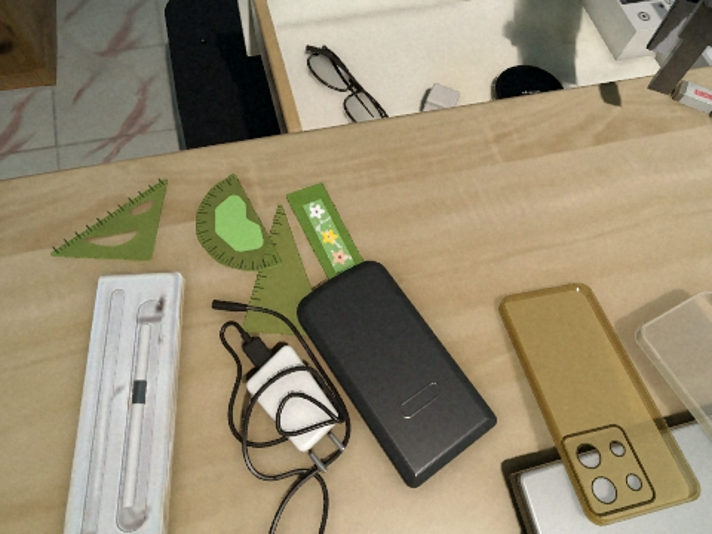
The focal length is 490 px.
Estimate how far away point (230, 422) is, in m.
0.34
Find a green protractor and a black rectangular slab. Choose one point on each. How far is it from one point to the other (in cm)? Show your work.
Green protractor: at (221, 215), depth ≈ 40.4 cm
Black rectangular slab: at (371, 358), depth ≈ 35.5 cm
Difference across the image ≈ 16.4 cm
Depth difference = 40.4 - 35.5 = 4.9 cm
Straight-line distance = √(difference across the image² + depth difference²) = √(16.4² + 4.9²) = 17.1 cm
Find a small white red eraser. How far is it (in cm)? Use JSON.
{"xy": [690, 92], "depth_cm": 49.4}
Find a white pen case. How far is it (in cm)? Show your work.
Position in the image: (143, 433)
Edges: (81, 400), (176, 406)
Size in the image = √((176 - 81)² + (406 - 400)²) = 95 px
Physical size ≈ 6.2 cm
Distance = focal length × physical size / size in the image = 490 × 6.2 / 95 = 32.0 cm
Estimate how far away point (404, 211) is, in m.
0.42
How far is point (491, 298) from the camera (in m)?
0.40
